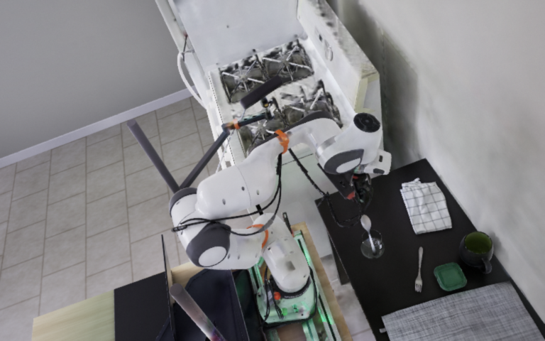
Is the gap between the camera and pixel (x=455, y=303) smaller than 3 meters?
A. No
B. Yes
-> B
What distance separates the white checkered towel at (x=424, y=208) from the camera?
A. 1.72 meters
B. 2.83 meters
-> A
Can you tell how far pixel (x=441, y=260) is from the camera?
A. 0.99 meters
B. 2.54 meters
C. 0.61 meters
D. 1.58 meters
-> D
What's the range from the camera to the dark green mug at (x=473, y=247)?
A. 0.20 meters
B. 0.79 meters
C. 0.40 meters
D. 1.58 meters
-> D
